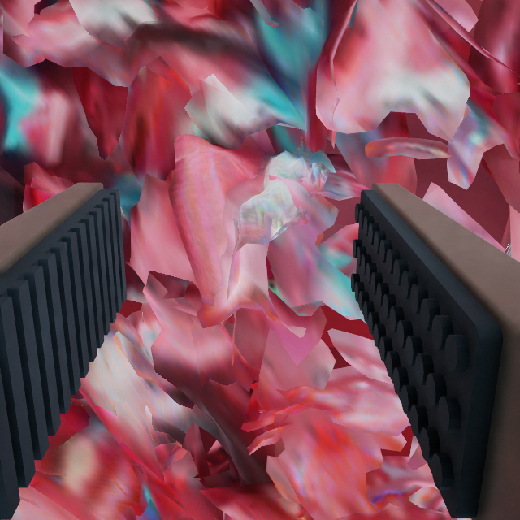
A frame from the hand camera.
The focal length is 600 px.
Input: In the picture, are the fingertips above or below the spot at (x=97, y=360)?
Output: The fingertips appear above the spot at (x=97, y=360) in the picture.
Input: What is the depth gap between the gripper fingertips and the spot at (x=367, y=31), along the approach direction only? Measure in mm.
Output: 23mm forward.
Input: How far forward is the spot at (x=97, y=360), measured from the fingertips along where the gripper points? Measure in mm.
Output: Approx. 27mm.
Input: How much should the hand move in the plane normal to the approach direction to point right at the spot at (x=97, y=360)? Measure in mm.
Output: You'd move 33mm left and 36mm down.
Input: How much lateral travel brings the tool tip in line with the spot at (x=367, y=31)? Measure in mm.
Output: 24mm right or so.
